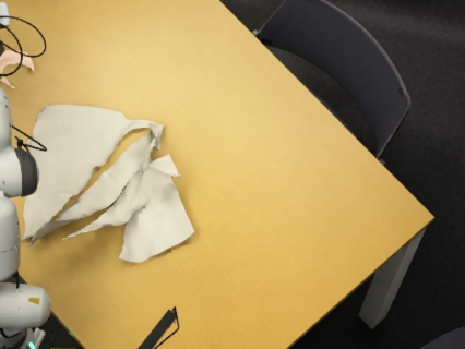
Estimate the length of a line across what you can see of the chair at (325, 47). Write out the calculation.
Physical size ≈ 46.6 cm
Edges: (281, 3), (401, 124)
Size in the image = √((401 − 281)² + (124 − 3)²) = 170 px
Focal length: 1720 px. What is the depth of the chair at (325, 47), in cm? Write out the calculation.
Distance = focal length × physical size ÷ size in the image = 1720 × 46.6 ÷ 170 = 471.5 cm
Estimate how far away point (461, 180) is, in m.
5.613
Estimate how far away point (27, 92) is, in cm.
461.8
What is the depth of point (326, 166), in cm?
455.4
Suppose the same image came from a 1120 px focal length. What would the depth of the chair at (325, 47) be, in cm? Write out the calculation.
Distance = focal length × physical size ÷ size in the image = 1120 × 46.6 ÷ 170 = 307.0 cm
